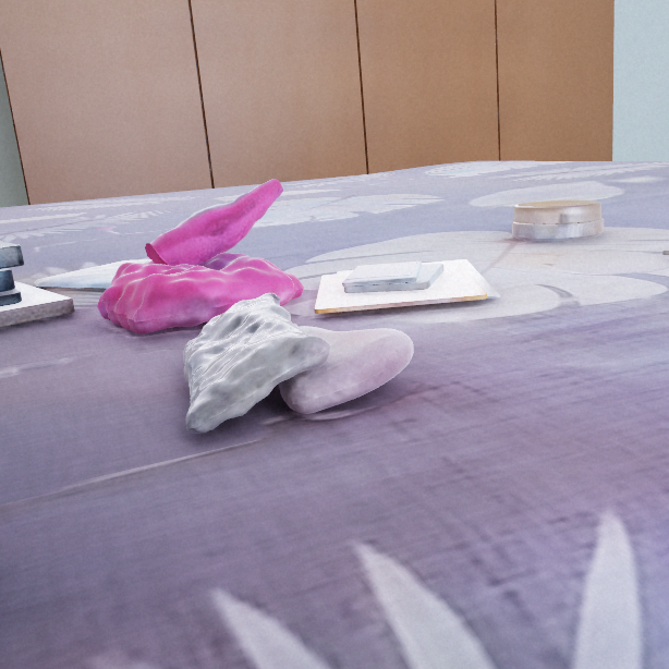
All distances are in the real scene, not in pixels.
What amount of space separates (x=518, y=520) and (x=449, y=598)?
3.2 cm

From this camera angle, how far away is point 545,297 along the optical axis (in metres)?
0.415

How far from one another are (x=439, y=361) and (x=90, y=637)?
18.7 centimetres

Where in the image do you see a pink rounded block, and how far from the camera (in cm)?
(362,353), 26.1 cm

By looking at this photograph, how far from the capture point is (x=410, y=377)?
0.956ft

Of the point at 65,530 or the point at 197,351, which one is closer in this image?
the point at 65,530

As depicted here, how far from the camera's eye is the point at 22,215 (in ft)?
4.497

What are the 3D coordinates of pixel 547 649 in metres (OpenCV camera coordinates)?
(0.041, 0.061, 0.146)

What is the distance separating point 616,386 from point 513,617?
0.130m

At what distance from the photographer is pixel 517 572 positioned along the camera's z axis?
16.2 cm

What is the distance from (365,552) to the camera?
0.171m

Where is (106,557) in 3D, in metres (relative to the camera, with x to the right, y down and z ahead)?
(-0.052, 0.051, 0.182)

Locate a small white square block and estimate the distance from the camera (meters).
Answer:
[409,290], 0.433 meters

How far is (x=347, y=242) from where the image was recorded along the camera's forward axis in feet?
2.374

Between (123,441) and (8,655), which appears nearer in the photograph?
(8,655)

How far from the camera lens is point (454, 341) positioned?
13.33 inches

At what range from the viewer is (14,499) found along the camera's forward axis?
0.219 m

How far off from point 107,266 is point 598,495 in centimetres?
54.1

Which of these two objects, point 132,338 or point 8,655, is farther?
point 132,338
